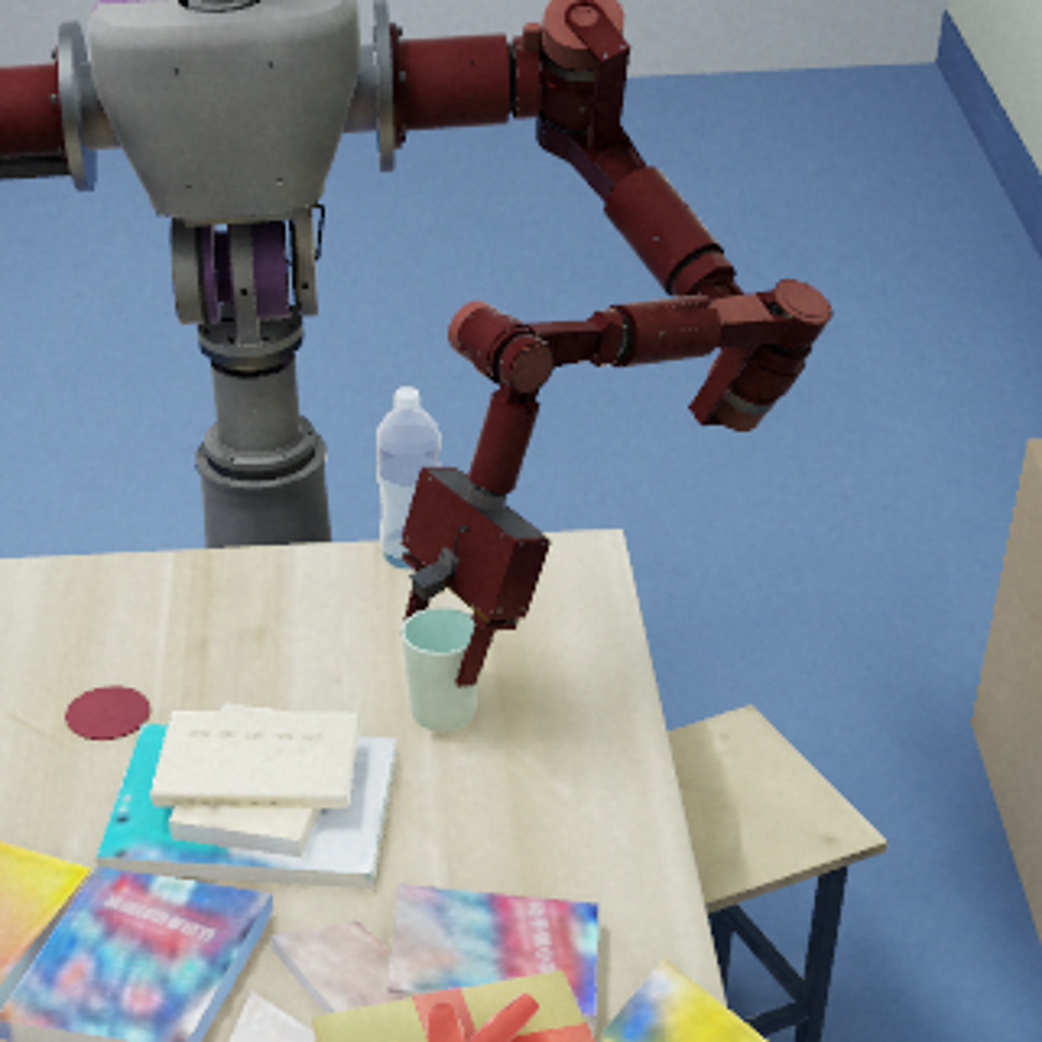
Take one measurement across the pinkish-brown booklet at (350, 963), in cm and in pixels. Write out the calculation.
Actual size ≈ 8.7 cm
Endpoints: (292, 976), (389, 956)
Apparent size = √((389 − 292)² + (976 − 956)²) = 99 px
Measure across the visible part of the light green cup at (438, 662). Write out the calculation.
Actual size ≈ 12.2 cm
Endpoints: (436, 607), (442, 730)
Apparent size = √((442 − 436)² + (730 − 607)²) = 123 px
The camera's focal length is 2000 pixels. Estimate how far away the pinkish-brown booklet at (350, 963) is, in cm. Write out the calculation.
Depth = focal length × actual size / apparent size = 2000 × 8.7 / 99 = 175.8 cm
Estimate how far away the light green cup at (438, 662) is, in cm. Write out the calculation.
Depth = focal length × actual size / apparent size = 2000 × 12.2 / 123 = 198.4 cm
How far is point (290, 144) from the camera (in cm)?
211.6
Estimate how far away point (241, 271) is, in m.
2.23
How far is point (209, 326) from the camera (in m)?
2.34
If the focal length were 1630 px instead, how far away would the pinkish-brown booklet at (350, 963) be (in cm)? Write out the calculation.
Depth = focal length × actual size / apparent size = 1630 × 8.7 / 99 = 143.2 cm
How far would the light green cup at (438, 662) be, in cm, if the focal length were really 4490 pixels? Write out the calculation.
Depth = focal length × actual size / apparent size = 4490 × 12.2 / 123 = 445.3 cm
